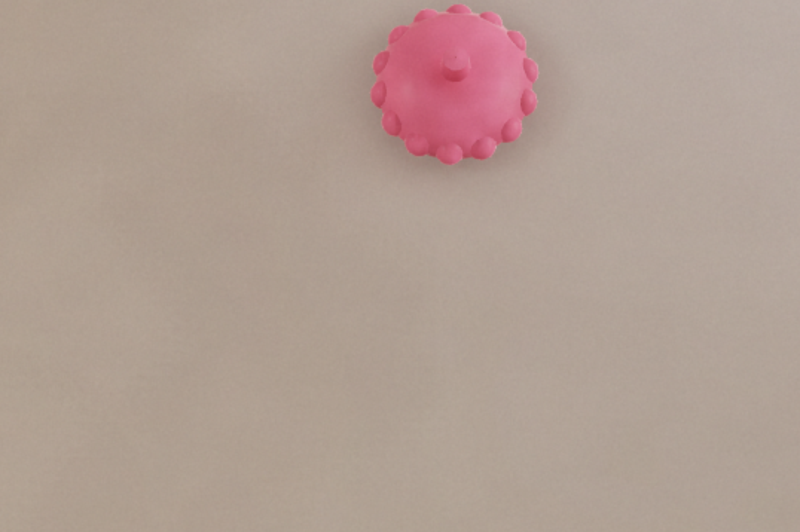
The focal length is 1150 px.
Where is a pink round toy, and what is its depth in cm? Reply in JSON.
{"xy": [442, 109], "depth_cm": 17.7}
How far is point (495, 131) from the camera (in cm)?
17.9
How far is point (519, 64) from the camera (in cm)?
18.0
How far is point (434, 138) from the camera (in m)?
0.179
